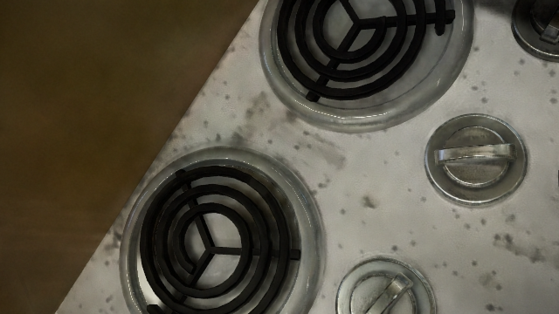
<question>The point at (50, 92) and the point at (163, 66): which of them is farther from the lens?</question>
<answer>The point at (163, 66).</answer>
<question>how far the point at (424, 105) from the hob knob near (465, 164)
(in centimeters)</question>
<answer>4.3 cm.</answer>
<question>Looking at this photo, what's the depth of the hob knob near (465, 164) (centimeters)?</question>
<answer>29.0 cm.</answer>
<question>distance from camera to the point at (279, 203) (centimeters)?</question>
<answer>31.6 cm.</answer>
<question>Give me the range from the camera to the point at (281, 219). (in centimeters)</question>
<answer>30.9 cm.</answer>
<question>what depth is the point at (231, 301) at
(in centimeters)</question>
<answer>30.6 cm.</answer>
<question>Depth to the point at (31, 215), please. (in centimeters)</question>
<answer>30.4 cm.</answer>
